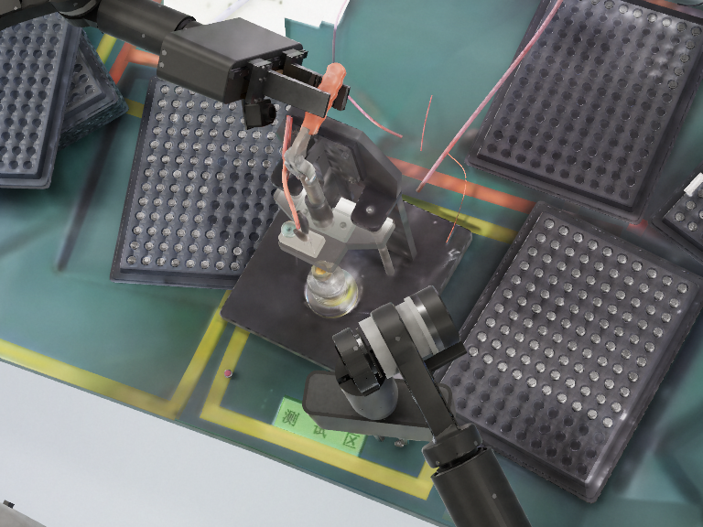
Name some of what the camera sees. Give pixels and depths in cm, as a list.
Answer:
- tray [537,360]: 141.5 cm

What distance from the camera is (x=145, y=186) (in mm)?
1581

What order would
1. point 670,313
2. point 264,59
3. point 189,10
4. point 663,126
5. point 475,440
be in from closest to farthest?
point 475,440, point 264,59, point 670,313, point 663,126, point 189,10

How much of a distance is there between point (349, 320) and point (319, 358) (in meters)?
0.06

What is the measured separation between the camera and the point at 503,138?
5.029 feet

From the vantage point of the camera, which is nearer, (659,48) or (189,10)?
(659,48)

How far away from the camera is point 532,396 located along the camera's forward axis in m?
1.40

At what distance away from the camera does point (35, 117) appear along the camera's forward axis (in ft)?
5.20

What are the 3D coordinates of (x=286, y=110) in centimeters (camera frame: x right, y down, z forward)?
(-8.1, -18.9, 159.5)

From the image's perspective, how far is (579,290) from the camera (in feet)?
4.72

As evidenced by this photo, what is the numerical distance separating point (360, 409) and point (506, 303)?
0.29 metres

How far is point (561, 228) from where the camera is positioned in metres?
1.47

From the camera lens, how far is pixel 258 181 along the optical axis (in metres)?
1.56

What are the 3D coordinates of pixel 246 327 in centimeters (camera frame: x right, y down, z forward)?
(-12.0, 7.3, 147.5)

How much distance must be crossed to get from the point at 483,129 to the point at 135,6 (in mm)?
482

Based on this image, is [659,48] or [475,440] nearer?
[475,440]

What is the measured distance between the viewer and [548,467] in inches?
54.28

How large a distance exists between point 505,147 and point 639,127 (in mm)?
157
